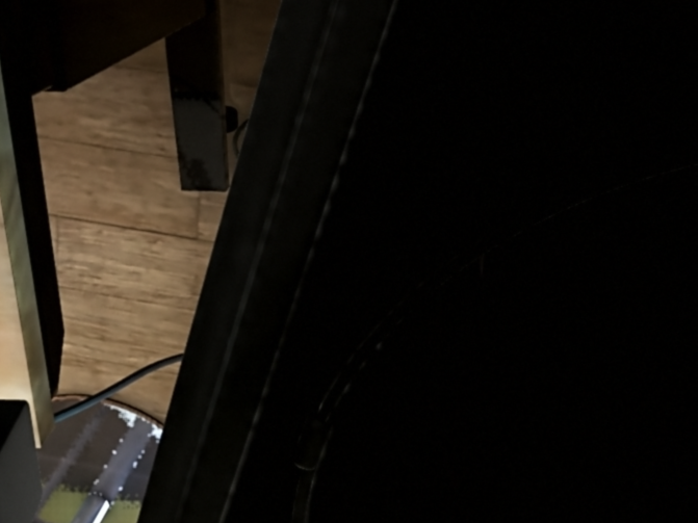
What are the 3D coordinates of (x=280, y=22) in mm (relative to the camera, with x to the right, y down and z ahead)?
(-8, -26, 98)

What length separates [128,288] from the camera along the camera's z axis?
1558 mm

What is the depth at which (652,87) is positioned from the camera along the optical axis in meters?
0.108

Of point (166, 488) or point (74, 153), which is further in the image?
point (74, 153)

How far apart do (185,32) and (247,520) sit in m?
1.183

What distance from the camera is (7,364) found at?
676mm

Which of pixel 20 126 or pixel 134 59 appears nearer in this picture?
pixel 20 126

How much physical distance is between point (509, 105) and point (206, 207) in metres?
1.396

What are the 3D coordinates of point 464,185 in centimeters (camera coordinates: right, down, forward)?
(1.5, -1.0, 11.8)

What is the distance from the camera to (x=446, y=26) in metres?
0.103

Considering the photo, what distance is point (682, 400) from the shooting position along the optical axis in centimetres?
22.7

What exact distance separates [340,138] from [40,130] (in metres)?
1.470

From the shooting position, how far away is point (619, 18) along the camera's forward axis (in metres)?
0.102

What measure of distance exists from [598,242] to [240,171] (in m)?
0.129

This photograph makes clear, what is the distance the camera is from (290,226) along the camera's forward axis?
0.104 meters

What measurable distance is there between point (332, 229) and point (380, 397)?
7.7 cm

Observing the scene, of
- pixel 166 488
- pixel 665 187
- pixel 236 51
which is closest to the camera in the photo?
pixel 166 488

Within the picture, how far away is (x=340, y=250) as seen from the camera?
121mm

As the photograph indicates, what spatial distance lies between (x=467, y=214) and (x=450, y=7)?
1.19 inches

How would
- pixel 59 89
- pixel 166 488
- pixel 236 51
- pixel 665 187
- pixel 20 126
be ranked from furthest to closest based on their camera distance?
pixel 236 51, pixel 59 89, pixel 20 126, pixel 665 187, pixel 166 488

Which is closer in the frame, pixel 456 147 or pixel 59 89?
pixel 456 147

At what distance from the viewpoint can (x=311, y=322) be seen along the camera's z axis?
0.417 ft

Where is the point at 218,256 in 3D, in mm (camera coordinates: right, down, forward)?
(-16, -1, 111)
